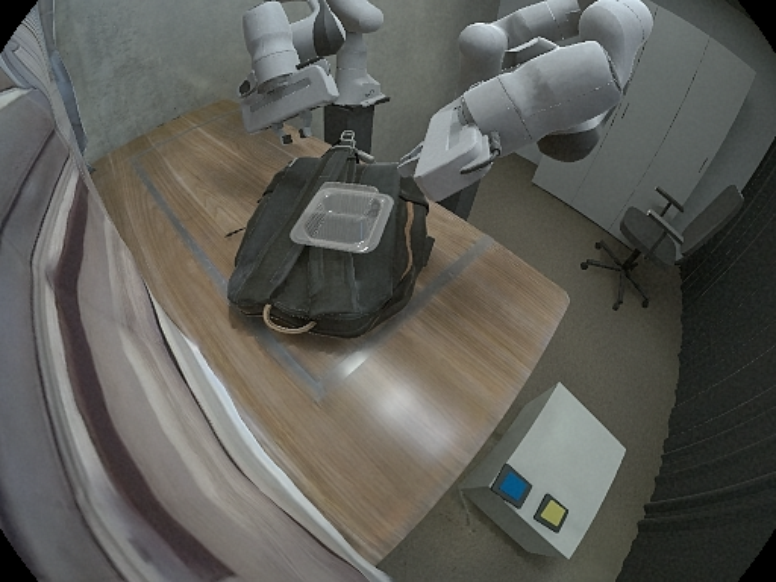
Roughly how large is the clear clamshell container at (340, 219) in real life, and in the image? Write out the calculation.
Actual size ≈ 12.5 cm
Edges: (304, 210), (386, 223)
Size in pixels = sqrt((386 - 304)^2 + (223 - 210)^2) = 83 px
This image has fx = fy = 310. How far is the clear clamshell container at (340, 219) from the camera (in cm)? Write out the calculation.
Distance from the camera = focal length * actual size / size in pixels = 310 * 12.5 / 83 = 46.7 cm
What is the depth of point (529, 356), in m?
0.470
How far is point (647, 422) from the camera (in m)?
1.237
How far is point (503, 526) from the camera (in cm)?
91.6
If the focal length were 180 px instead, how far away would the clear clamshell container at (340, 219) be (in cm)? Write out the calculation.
Distance from the camera = focal length * actual size / size in pixels = 180 * 12.5 / 83 = 27.1 cm
